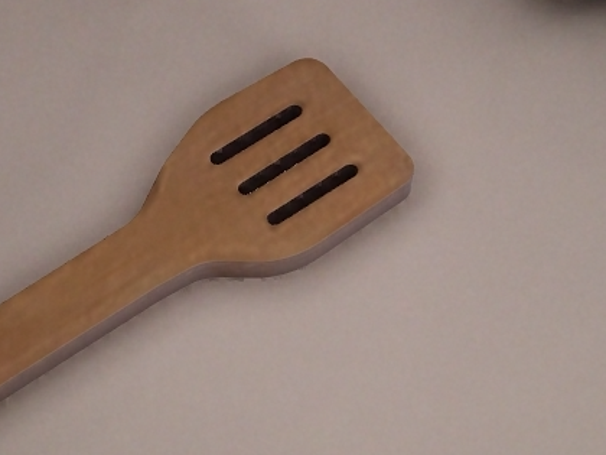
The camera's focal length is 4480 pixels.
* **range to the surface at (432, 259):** 91 cm.
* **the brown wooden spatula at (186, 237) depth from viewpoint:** 90 cm.
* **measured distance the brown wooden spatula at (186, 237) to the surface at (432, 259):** 5 cm.
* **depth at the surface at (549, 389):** 89 cm.
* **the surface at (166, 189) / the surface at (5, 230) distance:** 3 cm.
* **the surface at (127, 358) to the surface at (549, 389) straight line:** 8 cm.
